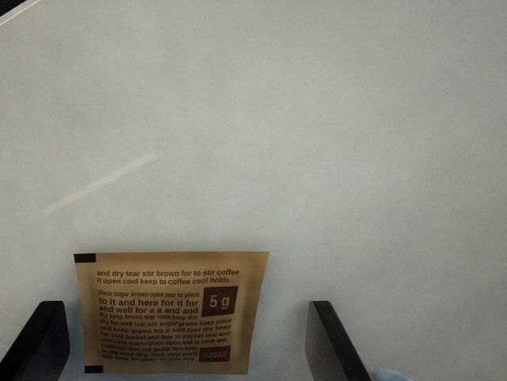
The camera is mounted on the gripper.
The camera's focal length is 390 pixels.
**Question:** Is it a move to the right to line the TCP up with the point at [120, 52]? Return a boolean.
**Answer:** false

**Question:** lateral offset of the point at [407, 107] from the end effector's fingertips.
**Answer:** right 7.0 cm

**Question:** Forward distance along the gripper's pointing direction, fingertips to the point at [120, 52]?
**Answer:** 0.6 cm

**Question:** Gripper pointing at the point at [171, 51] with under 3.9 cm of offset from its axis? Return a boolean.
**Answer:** false

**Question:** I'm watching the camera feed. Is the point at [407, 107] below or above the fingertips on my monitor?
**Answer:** above

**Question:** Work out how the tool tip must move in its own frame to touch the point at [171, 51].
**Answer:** left 0.4 cm, up 8.4 cm and forward 0.6 cm

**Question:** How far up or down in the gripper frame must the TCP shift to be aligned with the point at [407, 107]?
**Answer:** up 6.8 cm

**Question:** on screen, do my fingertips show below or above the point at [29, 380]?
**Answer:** above

